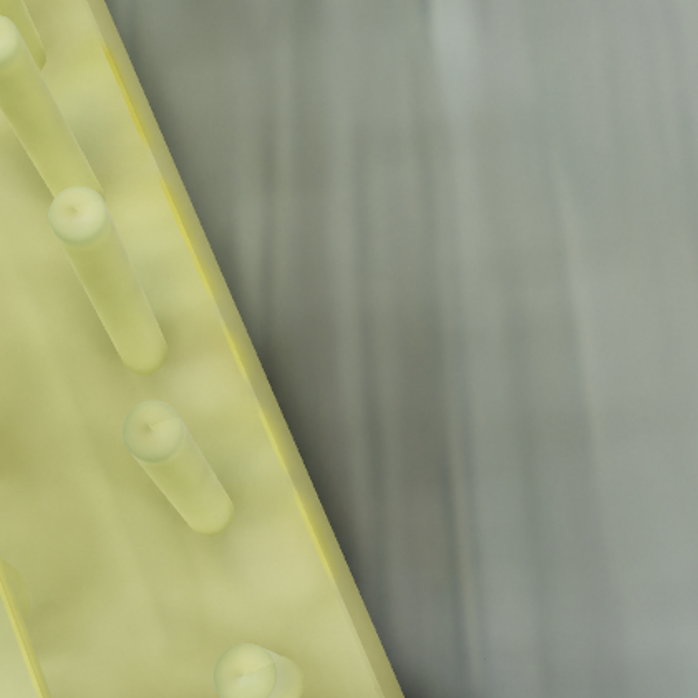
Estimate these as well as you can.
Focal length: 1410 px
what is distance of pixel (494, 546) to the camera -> Depth: 260 mm.
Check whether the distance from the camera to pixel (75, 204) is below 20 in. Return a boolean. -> true
